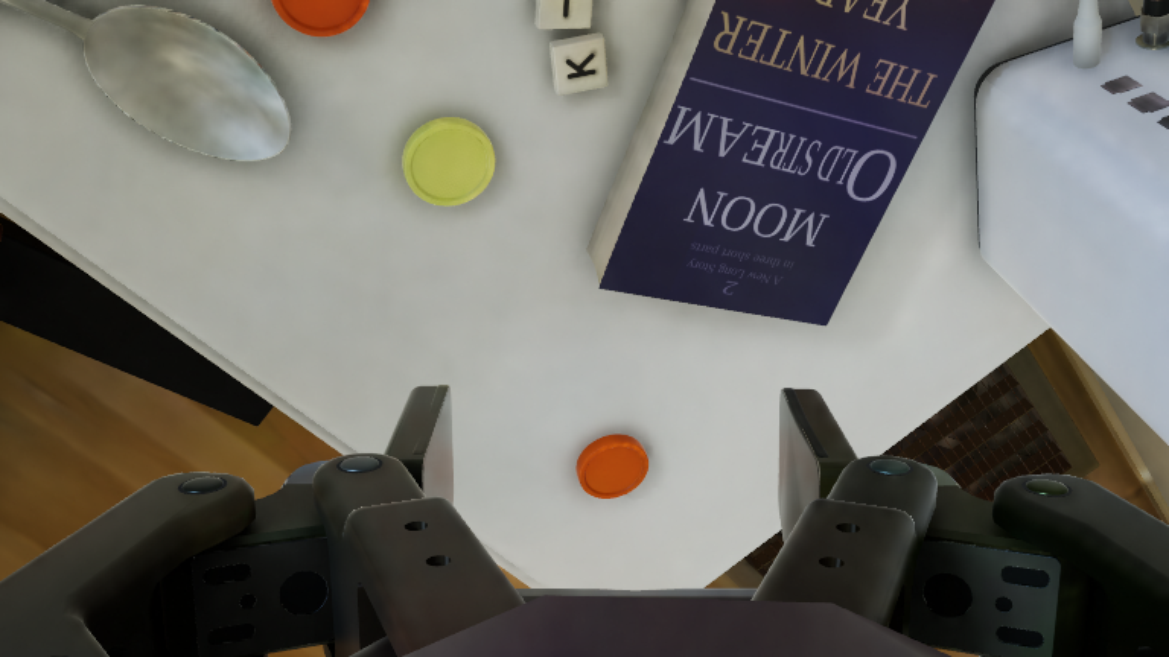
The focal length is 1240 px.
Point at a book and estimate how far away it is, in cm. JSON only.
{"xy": [769, 113], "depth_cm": 44.2}
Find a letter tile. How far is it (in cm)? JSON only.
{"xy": [583, 57], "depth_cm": 43.6}
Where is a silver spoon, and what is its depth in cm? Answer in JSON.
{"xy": [216, 108], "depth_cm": 41.0}
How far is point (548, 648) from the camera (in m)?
0.066
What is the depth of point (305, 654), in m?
1.434
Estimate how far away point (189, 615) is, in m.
0.149
